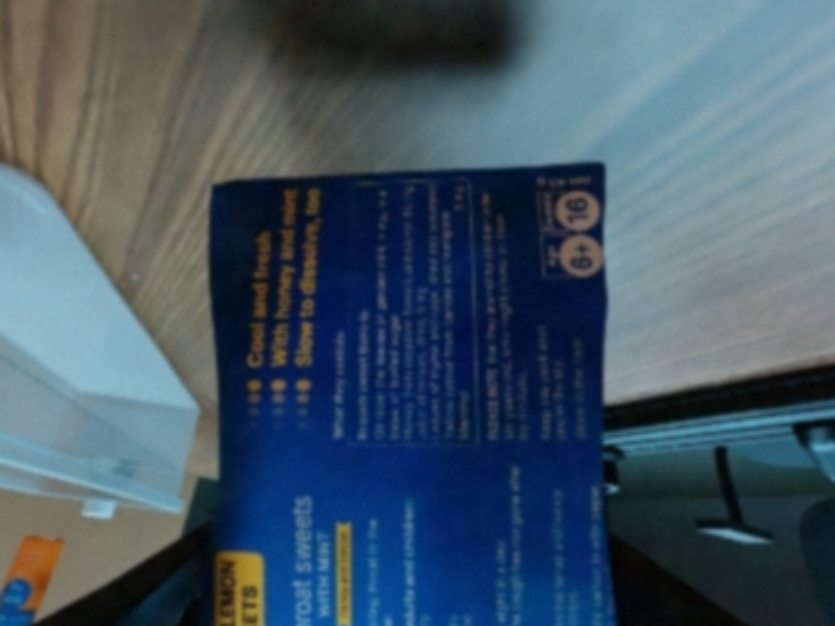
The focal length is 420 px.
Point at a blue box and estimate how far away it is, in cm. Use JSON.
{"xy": [480, 570], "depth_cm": 7.4}
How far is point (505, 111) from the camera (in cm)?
11.3
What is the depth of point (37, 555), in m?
0.312
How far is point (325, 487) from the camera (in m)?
0.077
